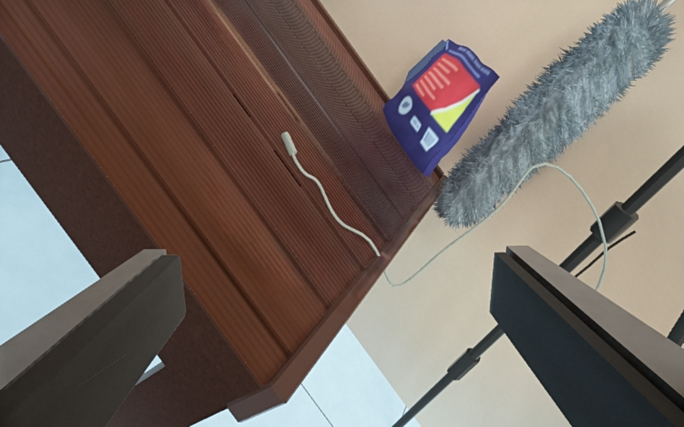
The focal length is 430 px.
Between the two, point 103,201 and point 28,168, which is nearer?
point 103,201

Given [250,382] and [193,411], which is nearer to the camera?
[250,382]

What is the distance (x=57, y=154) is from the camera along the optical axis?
0.937 ft

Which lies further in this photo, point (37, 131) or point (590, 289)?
point (37, 131)

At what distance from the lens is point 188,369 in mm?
302

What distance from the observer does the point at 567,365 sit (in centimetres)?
5.4

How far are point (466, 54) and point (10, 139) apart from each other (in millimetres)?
555

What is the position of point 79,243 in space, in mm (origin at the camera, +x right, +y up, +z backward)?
(-187, -21, -307)

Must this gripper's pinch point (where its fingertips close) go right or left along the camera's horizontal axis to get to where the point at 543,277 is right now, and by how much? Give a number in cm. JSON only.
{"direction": "right", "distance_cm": 3.2}

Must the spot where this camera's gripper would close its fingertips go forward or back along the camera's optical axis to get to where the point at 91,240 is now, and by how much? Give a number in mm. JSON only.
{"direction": "forward", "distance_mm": 220}

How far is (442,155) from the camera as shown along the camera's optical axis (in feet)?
2.20

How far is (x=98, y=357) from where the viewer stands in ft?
0.17

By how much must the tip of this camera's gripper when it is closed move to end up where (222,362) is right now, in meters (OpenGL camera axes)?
(-0.078, -0.085, -0.201)

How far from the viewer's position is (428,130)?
655 millimetres

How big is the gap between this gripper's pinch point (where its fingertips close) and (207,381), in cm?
25.7

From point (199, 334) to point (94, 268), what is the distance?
0.10 m

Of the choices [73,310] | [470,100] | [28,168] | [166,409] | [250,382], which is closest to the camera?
[73,310]

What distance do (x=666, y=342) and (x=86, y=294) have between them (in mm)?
74

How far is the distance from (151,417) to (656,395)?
393 mm

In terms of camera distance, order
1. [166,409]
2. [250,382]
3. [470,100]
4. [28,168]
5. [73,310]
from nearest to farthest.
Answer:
[73,310] → [250,382] → [28,168] → [166,409] → [470,100]

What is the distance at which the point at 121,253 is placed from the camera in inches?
11.48

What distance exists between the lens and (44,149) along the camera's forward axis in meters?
0.29

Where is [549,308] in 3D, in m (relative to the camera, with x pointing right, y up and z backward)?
(0.028, -0.013, -0.058)

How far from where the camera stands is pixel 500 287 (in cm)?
7.6

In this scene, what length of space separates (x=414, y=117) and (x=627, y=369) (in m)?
0.65

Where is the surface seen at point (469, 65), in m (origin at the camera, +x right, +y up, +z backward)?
(0.183, 0.212, -0.616)
